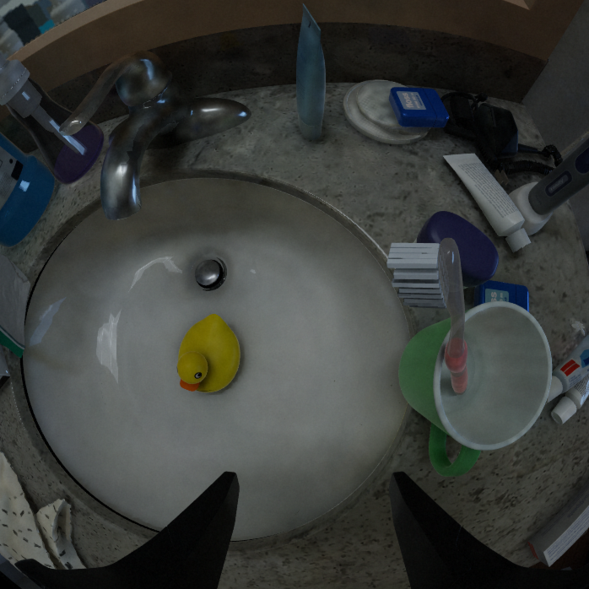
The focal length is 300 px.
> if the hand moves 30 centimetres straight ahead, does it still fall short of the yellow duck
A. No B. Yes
A
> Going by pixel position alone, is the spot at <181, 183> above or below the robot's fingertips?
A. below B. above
B
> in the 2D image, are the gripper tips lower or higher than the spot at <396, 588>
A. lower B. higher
B
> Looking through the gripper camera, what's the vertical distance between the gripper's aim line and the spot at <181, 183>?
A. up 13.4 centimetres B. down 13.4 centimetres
A
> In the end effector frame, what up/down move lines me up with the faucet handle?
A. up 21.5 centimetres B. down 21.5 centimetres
A
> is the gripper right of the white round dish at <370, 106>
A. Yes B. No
B
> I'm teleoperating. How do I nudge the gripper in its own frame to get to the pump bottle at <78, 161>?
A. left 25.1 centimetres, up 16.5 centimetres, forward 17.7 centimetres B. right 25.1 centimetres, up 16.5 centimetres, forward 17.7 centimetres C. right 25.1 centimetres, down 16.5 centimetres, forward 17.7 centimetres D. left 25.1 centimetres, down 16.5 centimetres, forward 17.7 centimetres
A
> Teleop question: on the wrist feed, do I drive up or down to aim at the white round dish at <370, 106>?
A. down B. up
B
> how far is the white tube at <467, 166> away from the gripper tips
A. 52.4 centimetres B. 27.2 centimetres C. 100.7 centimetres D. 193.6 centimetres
B
